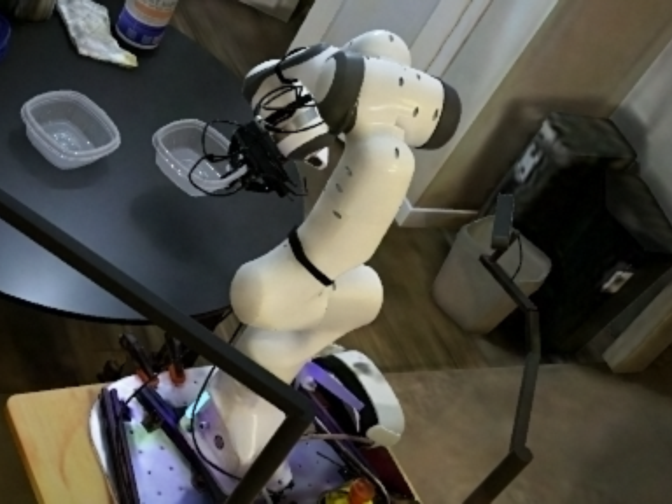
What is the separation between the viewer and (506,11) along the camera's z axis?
3.696 meters

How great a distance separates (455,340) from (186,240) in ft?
5.400

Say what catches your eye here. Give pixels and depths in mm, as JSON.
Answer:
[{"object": "black container", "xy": [620, 233], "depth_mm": 3658}, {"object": "clear container", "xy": [56, 158], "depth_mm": 2258}]

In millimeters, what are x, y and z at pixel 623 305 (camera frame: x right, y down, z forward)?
(937, 174, 3852)

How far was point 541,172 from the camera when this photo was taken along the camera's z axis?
3819mm

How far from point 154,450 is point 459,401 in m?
1.770

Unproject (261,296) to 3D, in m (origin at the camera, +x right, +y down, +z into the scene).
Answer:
(-0.109, 0.065, 1.715)

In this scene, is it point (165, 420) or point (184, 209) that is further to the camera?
point (184, 209)

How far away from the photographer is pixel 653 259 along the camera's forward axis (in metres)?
3.648

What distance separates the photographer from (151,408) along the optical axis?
78.07 inches

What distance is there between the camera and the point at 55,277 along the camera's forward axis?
2075 mm

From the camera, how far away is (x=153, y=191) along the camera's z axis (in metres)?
2.365

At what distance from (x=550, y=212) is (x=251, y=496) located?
8.885 feet

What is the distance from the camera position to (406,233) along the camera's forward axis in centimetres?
406.7

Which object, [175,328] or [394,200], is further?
[394,200]

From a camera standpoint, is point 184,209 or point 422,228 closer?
point 184,209

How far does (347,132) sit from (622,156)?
2.429 metres

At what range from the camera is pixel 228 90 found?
2.749m
